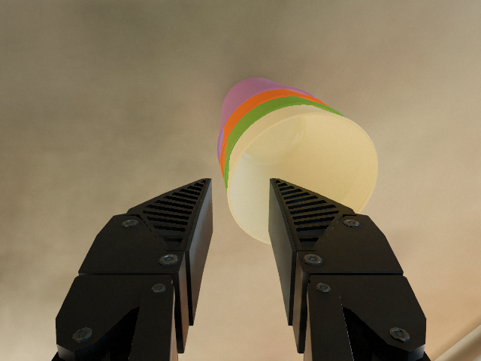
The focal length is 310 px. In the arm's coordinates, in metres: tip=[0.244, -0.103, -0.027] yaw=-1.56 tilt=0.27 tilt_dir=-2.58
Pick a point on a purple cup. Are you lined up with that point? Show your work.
Purple cup: at (255, 86)
Spot straight below the gripper: (230, 165)
Offset right in the picture ≈ 0.022 m
Offset up in the picture ≈ 0.036 m
Picture right, in the arm's axes = (cos(yaw), sin(yaw)) = (cos(-1.56), sin(-1.56)) = (0.011, -1.000)
Picture up, in the arm's axes = (-sin(yaw), cos(yaw)) = (1.000, 0.011)
Move = offset right * picture right + offset up * picture up = 0.022 * (0.011, -1.000) + 0.036 * (1.000, 0.011) = (0.036, -0.022) m
New position = tip + move = (0.244, -0.103) + (0.036, -0.022) = (0.280, -0.125) m
Length of the move = sqrt(0.036^2 + (-0.022)^2) = 0.042 m
Lined up (within 0.02 m)? 0.042 >= 0.02, so no
